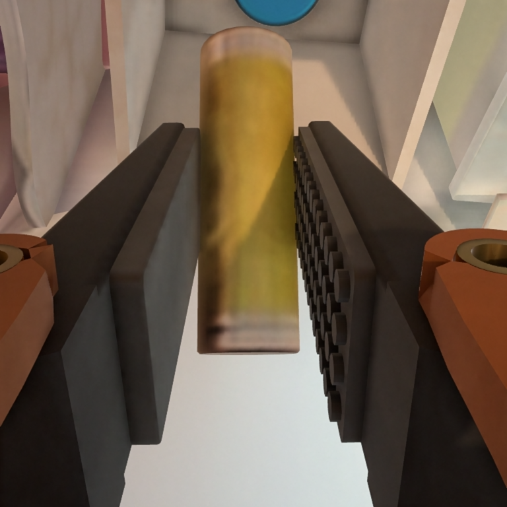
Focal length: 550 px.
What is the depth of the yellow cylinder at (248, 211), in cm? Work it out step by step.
Real size ≈ 6.1 cm
Edges: (248, 26), (248, 354)
Size in the image = 354 - 26 = 328 px
Depth = focal length · real size / size in the image = 550 · 6.1 / 328 = 10.2 cm
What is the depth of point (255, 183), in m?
0.10
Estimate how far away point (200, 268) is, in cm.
10.1
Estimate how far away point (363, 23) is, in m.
0.22
